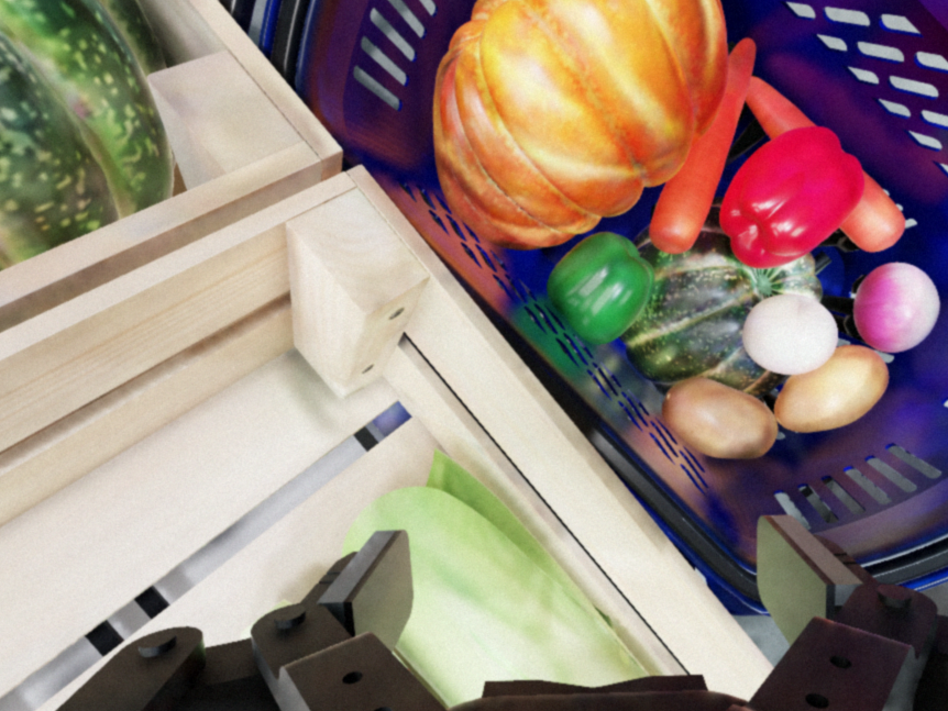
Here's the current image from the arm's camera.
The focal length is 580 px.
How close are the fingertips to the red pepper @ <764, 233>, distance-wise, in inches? 12.2 inches
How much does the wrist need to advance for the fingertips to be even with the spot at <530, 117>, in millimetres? 195 millimetres
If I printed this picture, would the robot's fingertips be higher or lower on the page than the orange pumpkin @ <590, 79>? Lower
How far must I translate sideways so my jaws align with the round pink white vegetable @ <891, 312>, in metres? 0.222 metres right
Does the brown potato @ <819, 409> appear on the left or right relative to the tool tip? Right
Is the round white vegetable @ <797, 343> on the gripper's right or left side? Right
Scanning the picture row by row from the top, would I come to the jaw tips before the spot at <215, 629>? Yep
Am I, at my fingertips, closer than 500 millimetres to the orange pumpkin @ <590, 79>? Yep
